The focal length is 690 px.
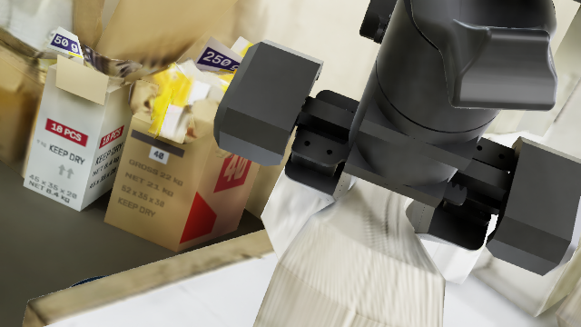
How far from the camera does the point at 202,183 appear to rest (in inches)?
82.97

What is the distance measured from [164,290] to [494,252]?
22.8 cm

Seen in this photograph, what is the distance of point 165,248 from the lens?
2191 millimetres

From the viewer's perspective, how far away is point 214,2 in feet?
6.74

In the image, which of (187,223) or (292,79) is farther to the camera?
(187,223)

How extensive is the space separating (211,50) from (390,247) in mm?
1882

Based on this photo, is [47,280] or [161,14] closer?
[47,280]

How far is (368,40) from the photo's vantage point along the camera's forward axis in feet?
7.21

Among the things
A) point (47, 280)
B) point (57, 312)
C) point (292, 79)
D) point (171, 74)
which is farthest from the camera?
point (171, 74)

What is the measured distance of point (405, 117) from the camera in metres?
0.28

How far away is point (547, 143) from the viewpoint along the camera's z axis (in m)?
0.60

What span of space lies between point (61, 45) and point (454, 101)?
2.05 m

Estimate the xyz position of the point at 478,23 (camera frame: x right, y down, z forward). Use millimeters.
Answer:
(62, -46, 229)

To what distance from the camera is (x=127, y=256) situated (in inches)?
82.06

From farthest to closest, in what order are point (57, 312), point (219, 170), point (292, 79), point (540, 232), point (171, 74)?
point (219, 170) → point (171, 74) → point (57, 312) → point (292, 79) → point (540, 232)

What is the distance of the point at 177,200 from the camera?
2122mm

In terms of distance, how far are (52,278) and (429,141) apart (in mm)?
1771

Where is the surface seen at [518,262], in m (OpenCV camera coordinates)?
(0.113, 0.049, 0.344)

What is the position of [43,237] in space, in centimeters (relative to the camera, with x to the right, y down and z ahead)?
(-72.2, 21.6, 202.7)

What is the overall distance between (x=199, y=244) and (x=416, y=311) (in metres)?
1.98

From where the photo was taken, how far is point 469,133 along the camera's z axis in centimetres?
28.5

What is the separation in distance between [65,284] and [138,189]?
1.261ft

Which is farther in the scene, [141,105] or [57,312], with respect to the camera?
[141,105]
